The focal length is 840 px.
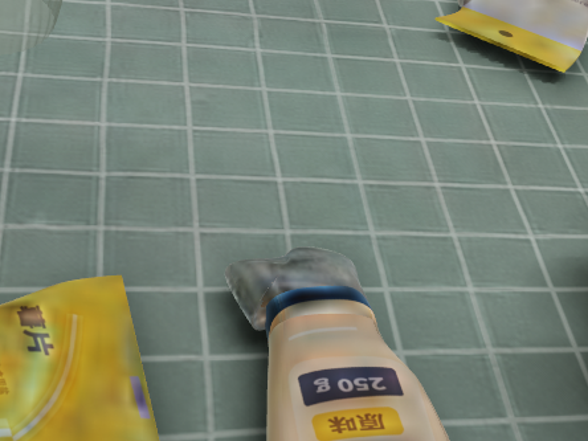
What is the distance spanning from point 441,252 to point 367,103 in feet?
0.41

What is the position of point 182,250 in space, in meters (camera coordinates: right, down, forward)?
(-0.058, 0.016, 0.434)

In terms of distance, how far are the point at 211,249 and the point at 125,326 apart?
0.263ft

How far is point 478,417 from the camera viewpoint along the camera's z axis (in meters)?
0.40

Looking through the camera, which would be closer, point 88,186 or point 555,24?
point 88,186

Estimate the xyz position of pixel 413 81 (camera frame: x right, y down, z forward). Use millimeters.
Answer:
(81, -94, 568)

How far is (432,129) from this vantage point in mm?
537

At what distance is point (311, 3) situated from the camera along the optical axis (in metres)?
0.61

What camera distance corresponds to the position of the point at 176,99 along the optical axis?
51.1cm

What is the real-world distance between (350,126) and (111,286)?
0.667 ft

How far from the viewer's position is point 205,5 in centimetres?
58.2

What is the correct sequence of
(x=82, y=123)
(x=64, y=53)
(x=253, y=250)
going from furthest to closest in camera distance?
1. (x=64, y=53)
2. (x=82, y=123)
3. (x=253, y=250)

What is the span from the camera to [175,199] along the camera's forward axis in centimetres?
45.7

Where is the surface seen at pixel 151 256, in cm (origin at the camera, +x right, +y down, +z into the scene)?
(-7.2, 1.8, 42.8)

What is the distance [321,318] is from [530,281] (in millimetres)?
151

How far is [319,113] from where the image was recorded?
0.53 metres

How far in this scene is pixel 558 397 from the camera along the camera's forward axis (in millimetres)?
413

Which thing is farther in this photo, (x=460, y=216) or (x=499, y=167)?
(x=499, y=167)

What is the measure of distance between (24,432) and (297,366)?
111 mm

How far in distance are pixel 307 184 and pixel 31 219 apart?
0.498 ft

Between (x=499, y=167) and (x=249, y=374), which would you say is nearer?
(x=249, y=374)

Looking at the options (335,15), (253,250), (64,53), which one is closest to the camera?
(253,250)

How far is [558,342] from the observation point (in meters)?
0.44
